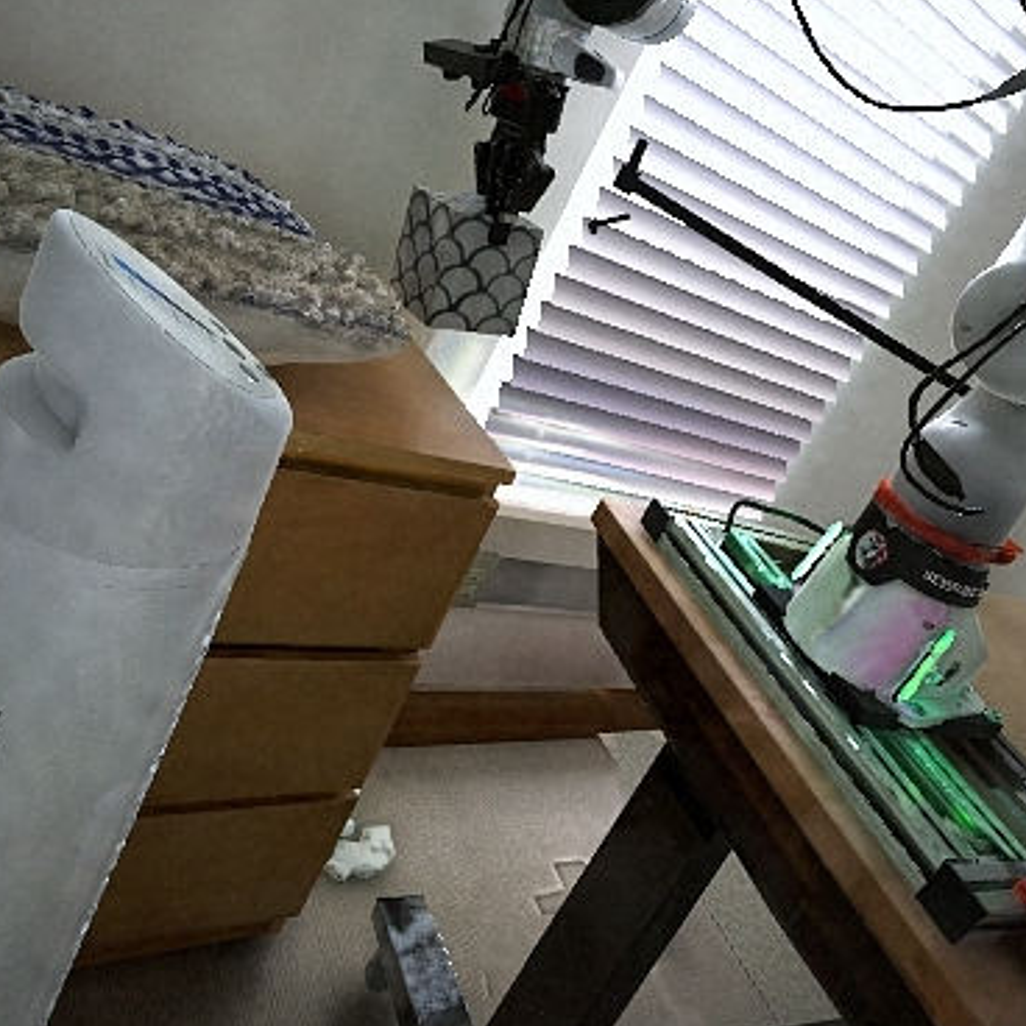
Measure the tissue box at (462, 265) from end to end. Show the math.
Physical span ≈ 15.6 cm
Edges: (395, 249), (529, 282)
Apparent span = √((529 − 395)² + (282 − 249)²) = 138 px
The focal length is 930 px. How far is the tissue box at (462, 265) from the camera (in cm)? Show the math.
Depth = focal length × physical span ÷ apparent span = 930 × 15.6 ÷ 138 = 105.1 cm
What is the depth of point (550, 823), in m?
1.685
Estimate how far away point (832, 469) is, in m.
2.189
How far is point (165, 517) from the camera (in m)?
0.402
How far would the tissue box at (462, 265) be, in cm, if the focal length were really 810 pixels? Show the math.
Depth = focal length × physical span ÷ apparent span = 810 × 15.6 ÷ 138 = 91.6 cm
